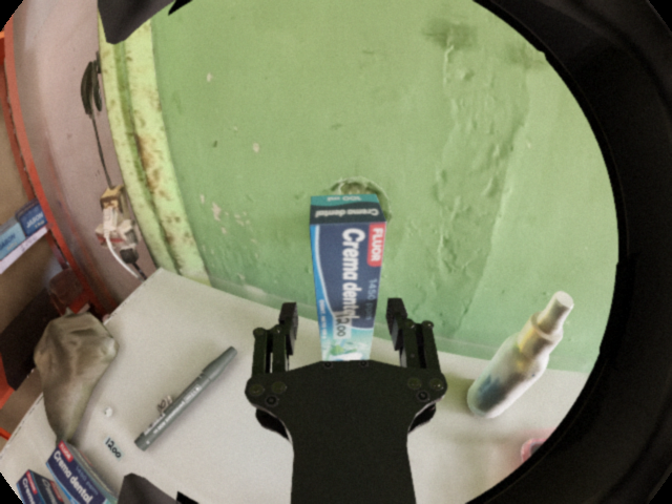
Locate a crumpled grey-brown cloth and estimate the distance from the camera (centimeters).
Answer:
(86, 347), 21.8 centimeters

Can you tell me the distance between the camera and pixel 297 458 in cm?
8.0

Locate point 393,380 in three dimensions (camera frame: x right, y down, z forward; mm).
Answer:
(25, 57, 112)

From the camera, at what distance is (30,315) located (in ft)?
1.936

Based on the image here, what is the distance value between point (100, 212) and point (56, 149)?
315mm

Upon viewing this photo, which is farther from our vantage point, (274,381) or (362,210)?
(362,210)

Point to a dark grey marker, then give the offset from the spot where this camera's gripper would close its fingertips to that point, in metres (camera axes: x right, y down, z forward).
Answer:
[197, 389], offset (-0.139, 0.098, 0.049)

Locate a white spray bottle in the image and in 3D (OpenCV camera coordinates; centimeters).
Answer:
(506,376), at (12.9, 9.4, 16.6)

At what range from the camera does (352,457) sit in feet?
0.264

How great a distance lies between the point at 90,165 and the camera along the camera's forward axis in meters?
0.476

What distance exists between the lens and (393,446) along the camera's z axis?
0.083m

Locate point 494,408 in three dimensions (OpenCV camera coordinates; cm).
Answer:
(13.9, 13.8, 18.8)

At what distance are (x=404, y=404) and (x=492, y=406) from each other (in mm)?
156

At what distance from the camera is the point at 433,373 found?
113 mm

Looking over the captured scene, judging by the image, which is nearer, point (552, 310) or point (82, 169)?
point (552, 310)

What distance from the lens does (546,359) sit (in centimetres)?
15.1

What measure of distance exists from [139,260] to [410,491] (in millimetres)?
788

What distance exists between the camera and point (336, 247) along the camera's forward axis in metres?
0.146

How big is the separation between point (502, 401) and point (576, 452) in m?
0.239

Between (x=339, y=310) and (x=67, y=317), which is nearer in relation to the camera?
(x=339, y=310)
